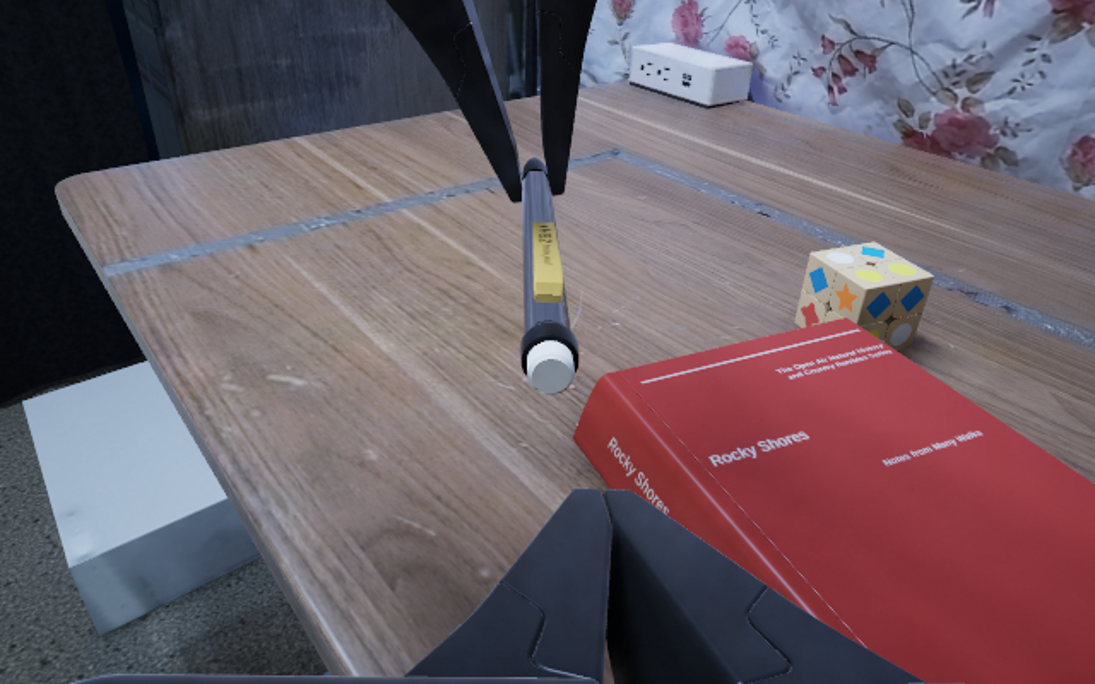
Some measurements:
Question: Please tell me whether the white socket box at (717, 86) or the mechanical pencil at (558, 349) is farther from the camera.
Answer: the white socket box

